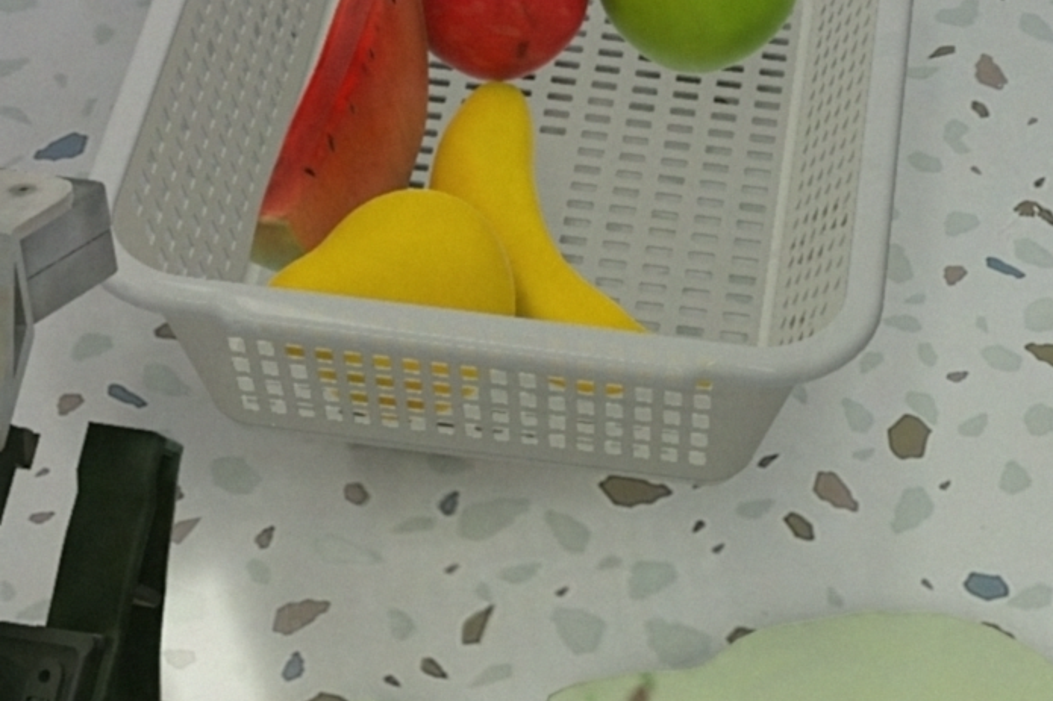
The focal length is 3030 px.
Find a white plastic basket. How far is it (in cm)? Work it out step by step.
Location: (738, 373)
Opposite edges: (140, 29), (901, 123)
Size in pixels = √((901 − 140)² + (123 − 29)²) = 767 px
Actual size ≈ 26.5 cm
Depth = focal length × actual size ÷ size in pixels = 3030 × 26.5 ÷ 767 = 104.7 cm
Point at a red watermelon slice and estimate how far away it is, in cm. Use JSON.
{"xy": [368, 96], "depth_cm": 110.3}
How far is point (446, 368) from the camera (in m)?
1.024
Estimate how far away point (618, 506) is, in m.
1.057
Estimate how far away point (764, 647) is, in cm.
101.2
